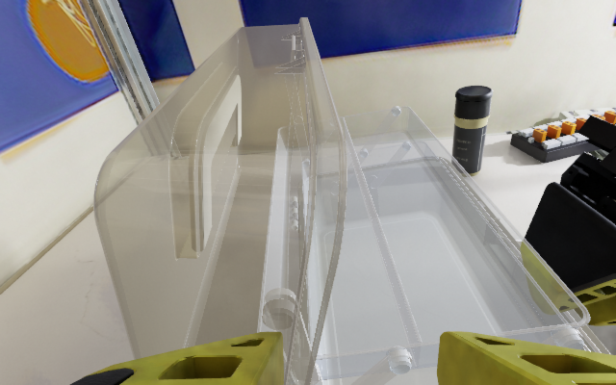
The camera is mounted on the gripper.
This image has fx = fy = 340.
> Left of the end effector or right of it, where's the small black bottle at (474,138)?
Right, I think.
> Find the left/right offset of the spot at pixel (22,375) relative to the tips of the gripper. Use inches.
10.4 inches to the left or so.
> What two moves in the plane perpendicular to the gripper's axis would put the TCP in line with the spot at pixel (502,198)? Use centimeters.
It's 21.4 centimeters to the right and 2.6 centimeters down.
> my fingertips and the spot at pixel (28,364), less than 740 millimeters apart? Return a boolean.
true
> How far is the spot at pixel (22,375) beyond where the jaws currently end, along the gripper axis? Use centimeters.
18.8 centimeters ahead.
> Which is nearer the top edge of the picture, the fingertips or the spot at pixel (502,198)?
The spot at pixel (502,198) is nearer the top of the picture than the fingertips.
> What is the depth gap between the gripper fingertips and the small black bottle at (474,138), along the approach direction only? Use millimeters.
334 millimeters in the pointing direction.
